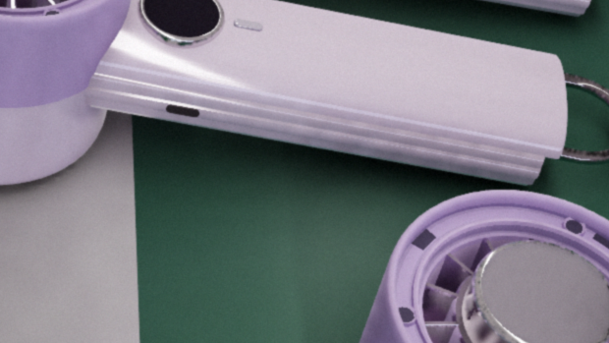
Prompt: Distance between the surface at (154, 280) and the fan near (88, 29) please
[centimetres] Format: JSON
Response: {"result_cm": 6.5}

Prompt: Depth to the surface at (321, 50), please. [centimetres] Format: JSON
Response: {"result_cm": 42.3}

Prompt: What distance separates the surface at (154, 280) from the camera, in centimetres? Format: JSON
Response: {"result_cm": 41.7}

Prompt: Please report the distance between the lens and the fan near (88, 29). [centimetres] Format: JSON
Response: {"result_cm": 39.5}

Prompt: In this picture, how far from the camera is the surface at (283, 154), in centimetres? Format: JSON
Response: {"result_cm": 44.7}

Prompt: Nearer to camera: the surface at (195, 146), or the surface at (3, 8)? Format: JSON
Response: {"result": "surface at (3, 8)"}

